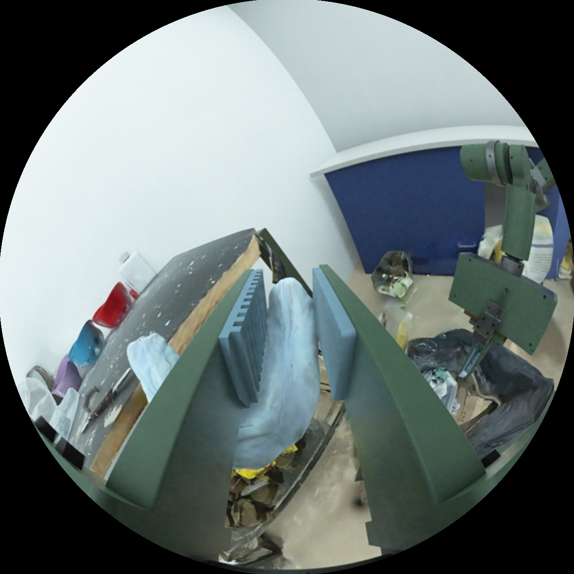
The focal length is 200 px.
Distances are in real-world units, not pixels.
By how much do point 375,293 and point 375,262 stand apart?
0.716 feet

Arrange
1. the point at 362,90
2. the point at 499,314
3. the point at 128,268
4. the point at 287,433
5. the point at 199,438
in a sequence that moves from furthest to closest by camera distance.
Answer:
the point at 362,90 → the point at 128,268 → the point at 499,314 → the point at 287,433 → the point at 199,438

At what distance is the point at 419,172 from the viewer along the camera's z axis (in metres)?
0.695

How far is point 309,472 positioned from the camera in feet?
1.398

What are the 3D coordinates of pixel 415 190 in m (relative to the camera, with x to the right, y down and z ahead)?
(0.651, -0.488, 0.774)

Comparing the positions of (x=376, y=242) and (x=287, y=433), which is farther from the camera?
(x=376, y=242)

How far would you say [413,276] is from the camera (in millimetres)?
1152

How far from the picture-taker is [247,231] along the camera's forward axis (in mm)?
257

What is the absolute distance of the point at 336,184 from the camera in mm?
1004

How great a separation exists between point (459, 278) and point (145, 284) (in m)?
0.685

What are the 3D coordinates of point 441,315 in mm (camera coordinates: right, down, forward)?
(852, 157, 862)

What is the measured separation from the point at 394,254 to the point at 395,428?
107.2 centimetres

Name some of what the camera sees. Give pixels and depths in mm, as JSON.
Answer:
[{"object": "white container", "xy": [138, 271], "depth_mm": 446}, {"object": "blue bowl", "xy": [87, 350], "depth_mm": 265}, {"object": "red bowl", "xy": [115, 312], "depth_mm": 336}, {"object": "knife", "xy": [108, 400], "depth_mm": 120}]

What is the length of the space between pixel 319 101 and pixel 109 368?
181.1 centimetres

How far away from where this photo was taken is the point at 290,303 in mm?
75

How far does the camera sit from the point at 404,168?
727mm

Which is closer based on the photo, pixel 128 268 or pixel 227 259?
pixel 227 259

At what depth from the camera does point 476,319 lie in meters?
0.175
